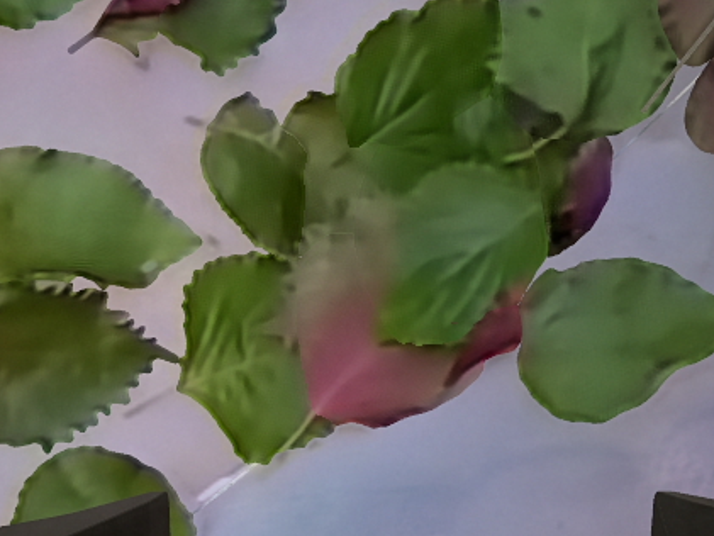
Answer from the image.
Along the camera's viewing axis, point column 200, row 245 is 0.387 m out.
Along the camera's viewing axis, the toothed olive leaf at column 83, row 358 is 0.378 m out.
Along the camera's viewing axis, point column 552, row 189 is 0.387 m out.
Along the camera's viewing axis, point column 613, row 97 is 0.385 m out.
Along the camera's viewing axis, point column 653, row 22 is 0.395 m out.
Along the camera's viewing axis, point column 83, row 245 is 0.348 m out.
